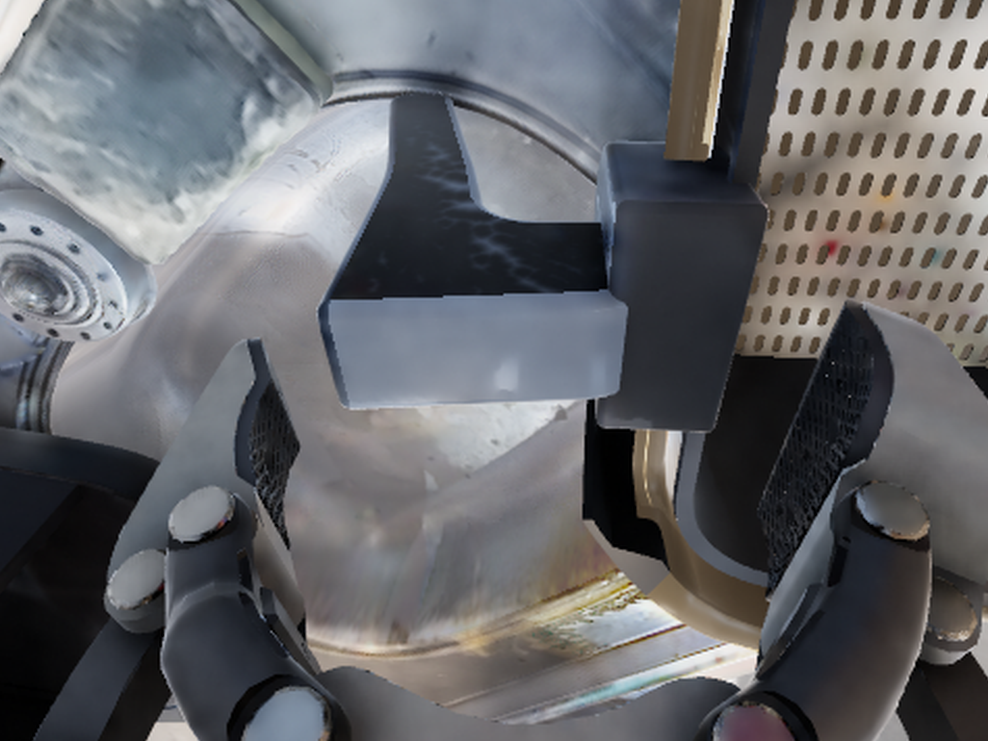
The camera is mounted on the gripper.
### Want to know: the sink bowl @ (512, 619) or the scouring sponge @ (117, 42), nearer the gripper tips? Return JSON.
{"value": "scouring sponge"}

